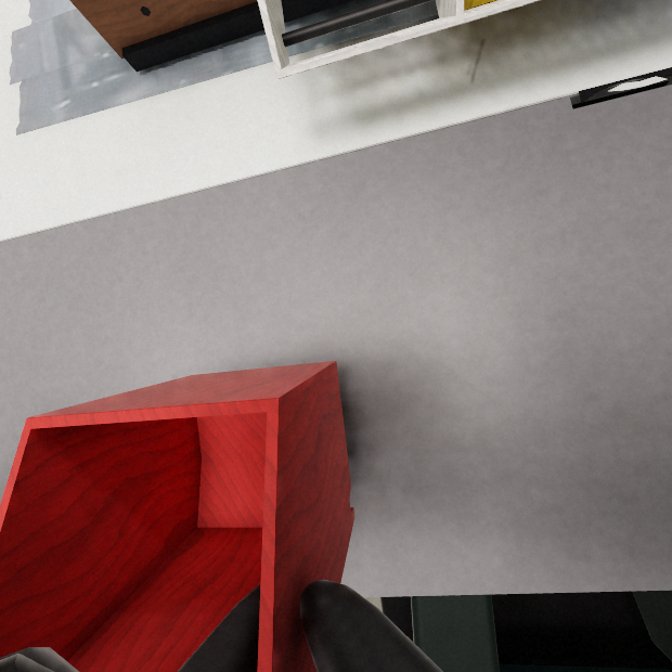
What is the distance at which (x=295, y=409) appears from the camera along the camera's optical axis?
0.083 m

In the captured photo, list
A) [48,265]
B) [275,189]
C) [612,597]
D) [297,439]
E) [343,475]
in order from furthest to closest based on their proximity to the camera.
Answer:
[612,597] > [48,265] > [275,189] > [343,475] > [297,439]

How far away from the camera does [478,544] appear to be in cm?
16.1

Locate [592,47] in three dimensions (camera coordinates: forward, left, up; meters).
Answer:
(0.170, -0.138, 0.156)

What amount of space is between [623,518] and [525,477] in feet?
0.142

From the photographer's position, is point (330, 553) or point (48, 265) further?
point (48, 265)

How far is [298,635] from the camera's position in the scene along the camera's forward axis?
0.070 meters

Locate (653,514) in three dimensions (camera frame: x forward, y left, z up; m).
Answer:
(0.149, -0.143, -0.080)

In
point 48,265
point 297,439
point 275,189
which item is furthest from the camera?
point 48,265

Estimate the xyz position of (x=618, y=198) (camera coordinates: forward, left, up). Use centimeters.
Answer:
(16.2, -14.3, 7.0)

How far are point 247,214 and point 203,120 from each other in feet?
0.252

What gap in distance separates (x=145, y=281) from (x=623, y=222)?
0.273 meters

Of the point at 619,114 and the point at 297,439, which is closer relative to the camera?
the point at 297,439

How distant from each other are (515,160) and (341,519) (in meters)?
0.195

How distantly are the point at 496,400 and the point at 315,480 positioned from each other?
11.2cm

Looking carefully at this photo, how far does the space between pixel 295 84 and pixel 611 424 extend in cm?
26.0

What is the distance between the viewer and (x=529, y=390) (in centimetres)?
16.2

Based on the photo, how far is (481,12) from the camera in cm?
12.5

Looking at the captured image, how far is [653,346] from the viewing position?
6.06 inches

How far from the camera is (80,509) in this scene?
9.6 cm

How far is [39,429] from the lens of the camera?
0.286 ft

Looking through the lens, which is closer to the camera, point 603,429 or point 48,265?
point 603,429

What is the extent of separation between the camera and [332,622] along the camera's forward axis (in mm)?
63
